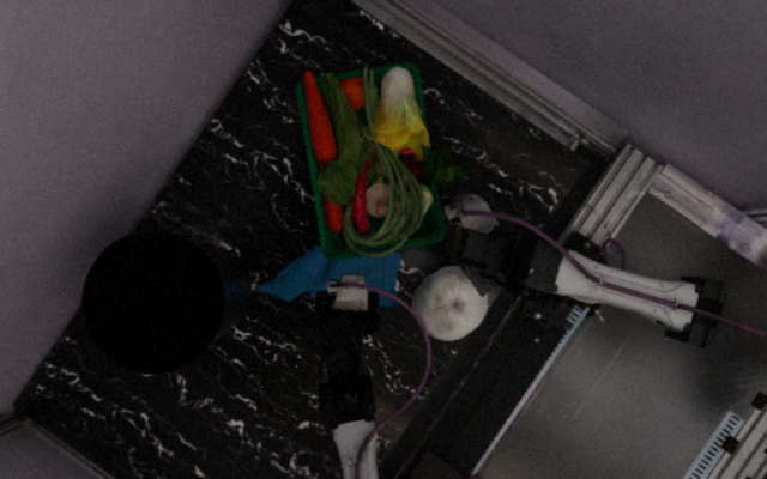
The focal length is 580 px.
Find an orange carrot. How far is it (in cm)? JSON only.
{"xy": [322, 152], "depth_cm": 112.3}
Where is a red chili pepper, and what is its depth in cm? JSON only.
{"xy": [358, 199], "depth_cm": 113.0}
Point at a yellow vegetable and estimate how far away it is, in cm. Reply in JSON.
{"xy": [396, 122], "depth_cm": 109.6}
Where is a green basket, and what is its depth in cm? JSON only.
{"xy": [325, 236], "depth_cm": 114.1}
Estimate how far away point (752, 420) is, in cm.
118.1
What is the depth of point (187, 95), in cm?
110.9
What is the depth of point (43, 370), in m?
1.209
